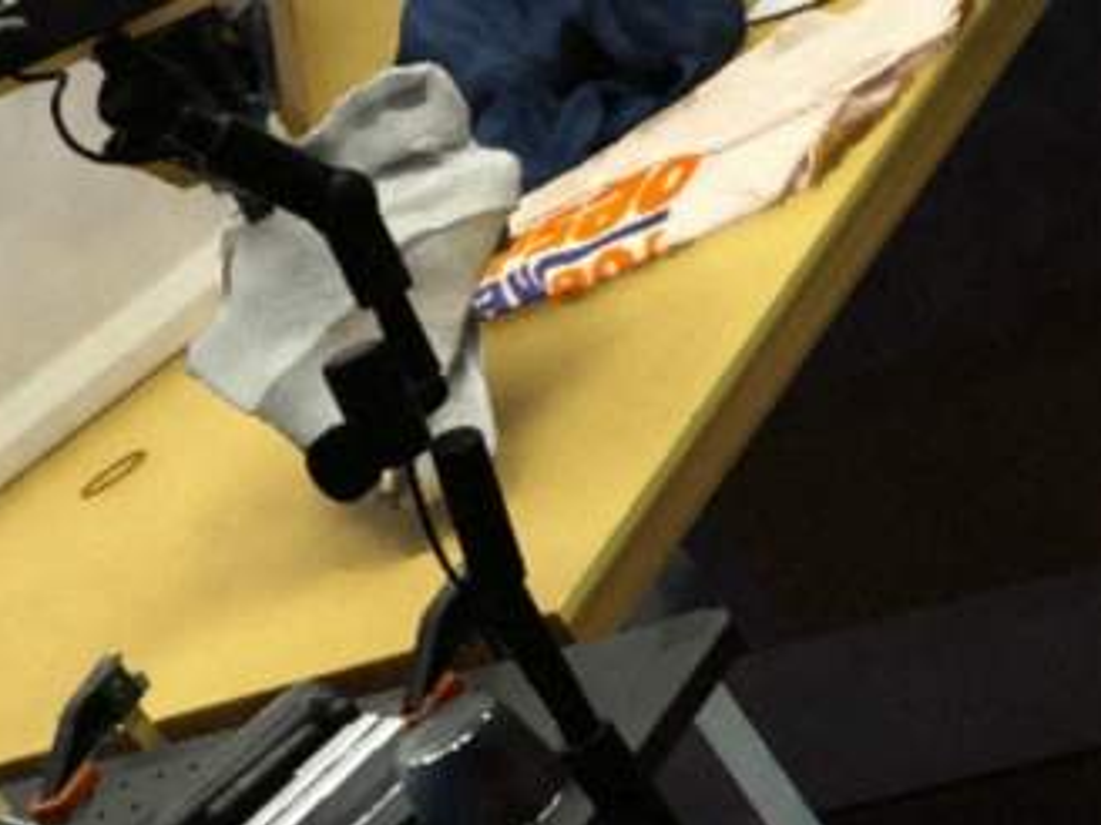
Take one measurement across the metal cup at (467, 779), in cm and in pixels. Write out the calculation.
Physical size ≈ 6.9 cm
Endpoints: (415, 814), (536, 733)
Size in the image = √((536 - 415)² + (814 - 733)²) = 146 px
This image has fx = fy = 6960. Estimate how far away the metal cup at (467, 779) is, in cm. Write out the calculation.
Depth = focal length × physical size / size in the image = 6960 × 6.9 / 146 = 328.9 cm
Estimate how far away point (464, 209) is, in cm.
365.2
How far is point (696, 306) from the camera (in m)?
3.69
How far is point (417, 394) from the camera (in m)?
3.14
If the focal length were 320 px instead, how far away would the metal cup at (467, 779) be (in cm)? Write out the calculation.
Depth = focal length × physical size / size in the image = 320 × 6.9 / 146 = 15.1 cm
